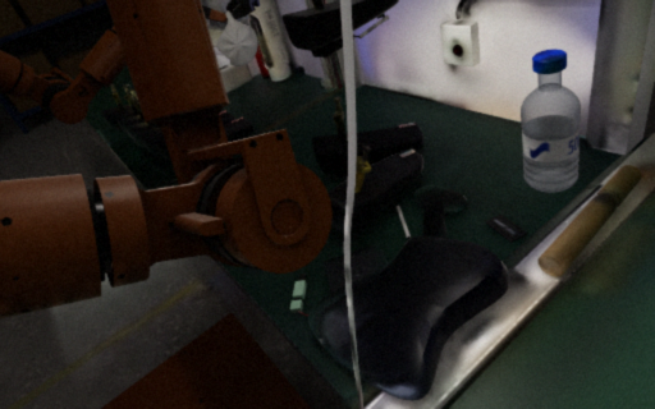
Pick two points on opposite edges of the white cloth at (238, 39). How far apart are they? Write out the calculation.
Physical span ≈ 8.2 cm
Edges: (231, 65), (243, 24)
Apparent span = sqrt((243 - 231)^2 + (65 - 24)^2) = 43 px
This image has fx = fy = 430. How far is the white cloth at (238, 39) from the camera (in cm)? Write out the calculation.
Depth = focal length * physical span / apparent span = 430 * 8.2 / 43 = 82.0 cm
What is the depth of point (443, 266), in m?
0.490
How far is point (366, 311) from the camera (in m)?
0.494
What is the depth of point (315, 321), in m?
0.511
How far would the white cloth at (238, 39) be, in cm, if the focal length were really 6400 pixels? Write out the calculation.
Depth = focal length * physical span / apparent span = 6400 * 8.2 / 43 = 1220.5 cm
